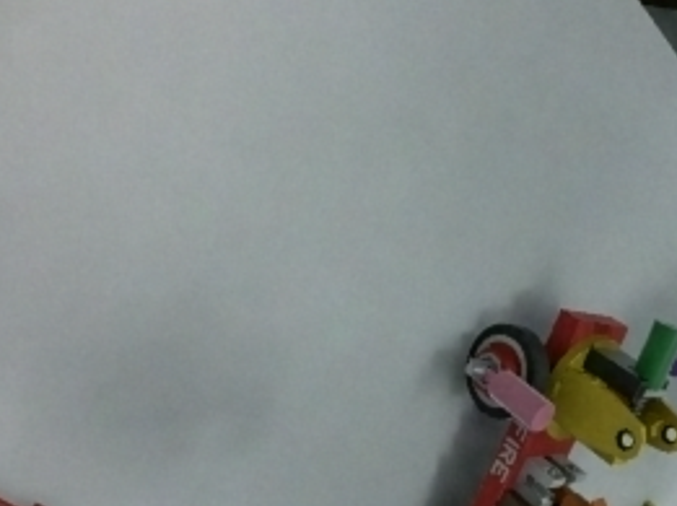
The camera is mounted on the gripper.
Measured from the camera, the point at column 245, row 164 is 0.244 m away.
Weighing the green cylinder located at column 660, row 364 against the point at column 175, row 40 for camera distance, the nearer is the point at column 175, row 40.
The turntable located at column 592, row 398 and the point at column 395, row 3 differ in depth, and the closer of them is the point at column 395, row 3.
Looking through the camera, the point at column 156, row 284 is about 0.242 m away.
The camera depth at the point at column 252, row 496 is 0.305 m.
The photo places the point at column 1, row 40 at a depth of 0.185 m.
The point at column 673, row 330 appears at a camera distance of 0.288 m.
